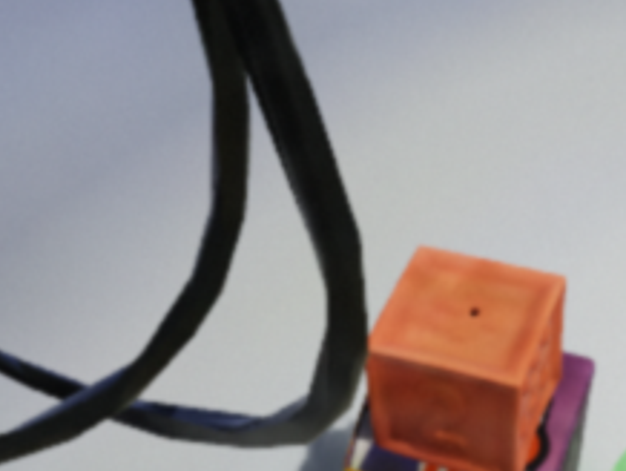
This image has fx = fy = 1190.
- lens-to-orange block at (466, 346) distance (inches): 15.2
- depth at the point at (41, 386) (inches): 9.4
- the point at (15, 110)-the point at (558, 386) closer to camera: point at (558, 386)
